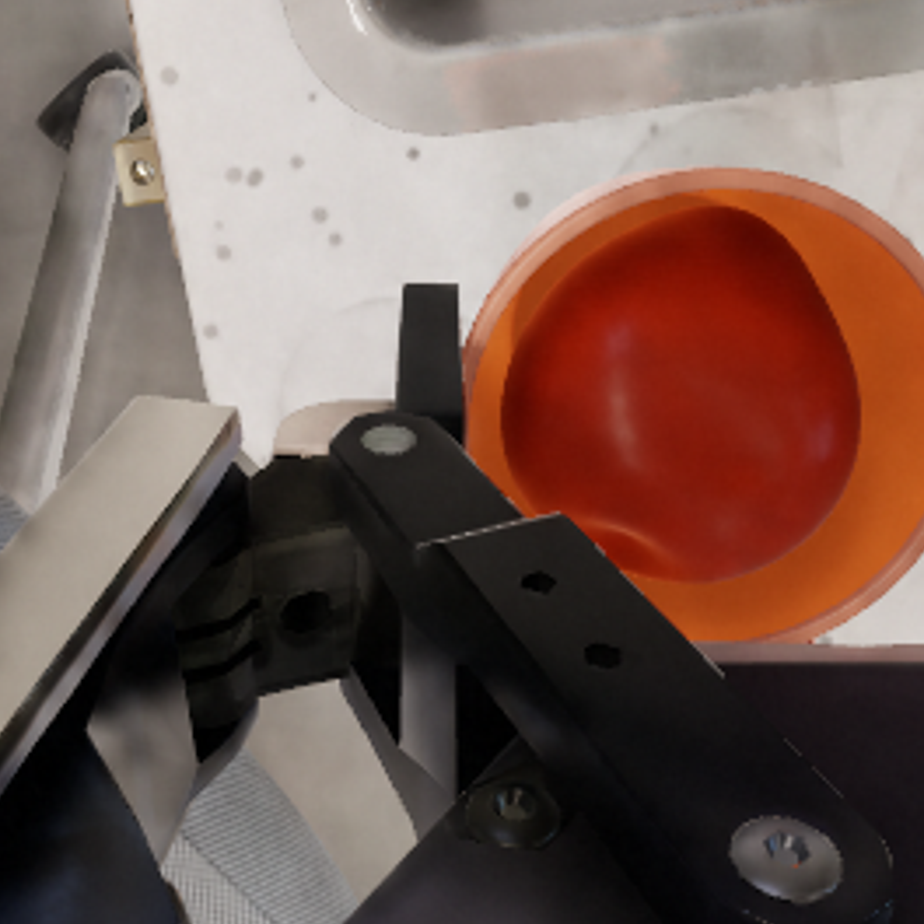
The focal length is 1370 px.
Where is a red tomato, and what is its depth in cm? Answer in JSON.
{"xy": [750, 414], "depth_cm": 14.9}
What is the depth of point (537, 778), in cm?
8.8
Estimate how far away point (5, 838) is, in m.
0.083
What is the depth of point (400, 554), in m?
0.107
